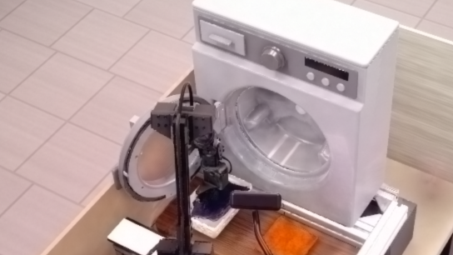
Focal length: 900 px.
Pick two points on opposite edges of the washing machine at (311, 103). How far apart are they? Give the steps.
Actual size ≈ 40.8 cm
Opposite edges: (193, 65), (388, 129)
Size in pixels = √((388 - 193)² + (129 - 65)²) = 205 px
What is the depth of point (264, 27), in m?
1.640
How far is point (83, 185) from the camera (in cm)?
320.5
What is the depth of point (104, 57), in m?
3.683
